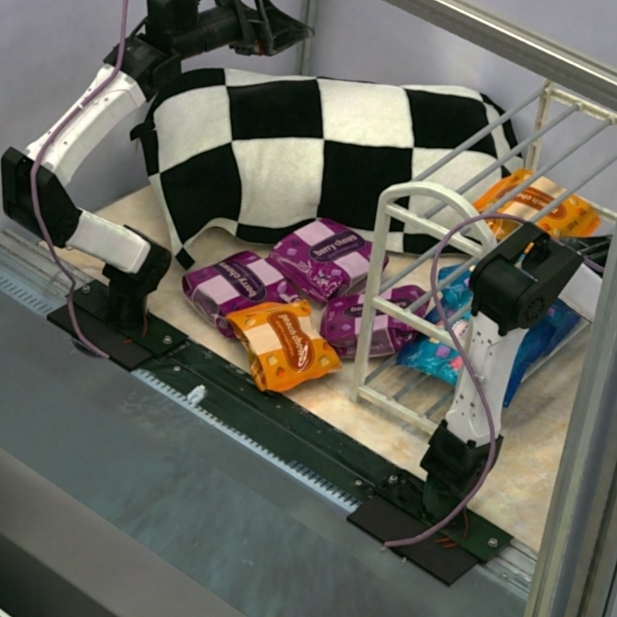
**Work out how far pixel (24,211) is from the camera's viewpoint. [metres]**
2.77 m.

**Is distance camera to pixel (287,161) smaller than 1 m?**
No.

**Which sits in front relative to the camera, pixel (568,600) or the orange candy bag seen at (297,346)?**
Pixel (568,600).

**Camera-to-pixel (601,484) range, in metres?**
2.19 m.

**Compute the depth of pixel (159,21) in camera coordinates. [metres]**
2.78 m.

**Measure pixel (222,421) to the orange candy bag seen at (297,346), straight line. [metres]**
0.17 m.

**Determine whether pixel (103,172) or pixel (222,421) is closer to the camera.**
Pixel (222,421).

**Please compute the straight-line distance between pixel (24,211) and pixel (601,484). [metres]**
0.98 m.

